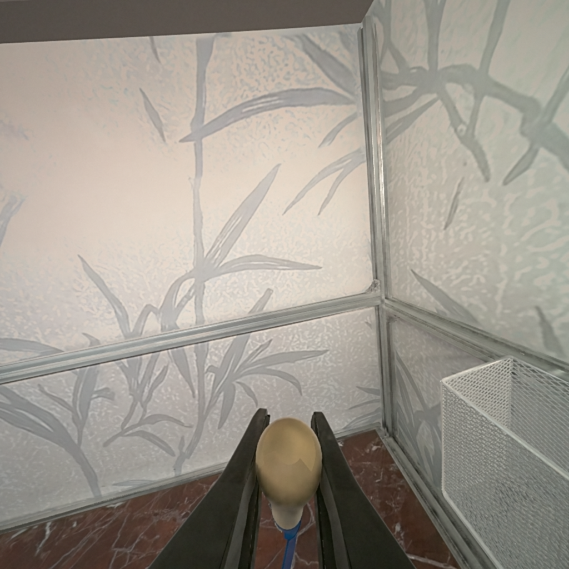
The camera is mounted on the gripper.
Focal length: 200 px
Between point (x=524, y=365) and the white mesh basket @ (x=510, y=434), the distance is 11.7 cm.
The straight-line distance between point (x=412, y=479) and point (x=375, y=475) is 9.9 cm.
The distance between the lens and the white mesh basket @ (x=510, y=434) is 15.9 cm.
